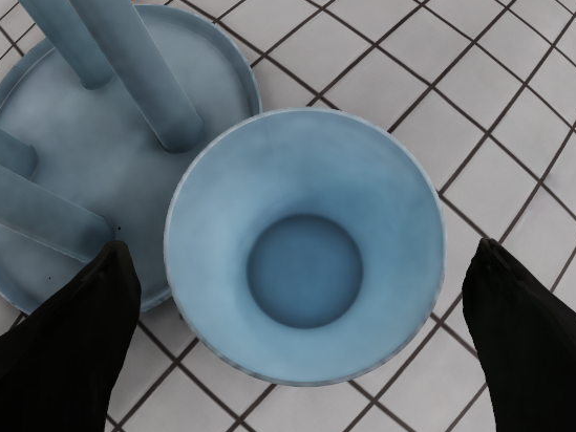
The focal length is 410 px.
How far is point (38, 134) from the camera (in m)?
0.192
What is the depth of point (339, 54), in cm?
20.9
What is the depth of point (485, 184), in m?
0.196
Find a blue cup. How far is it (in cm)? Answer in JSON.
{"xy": [354, 243], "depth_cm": 18.4}
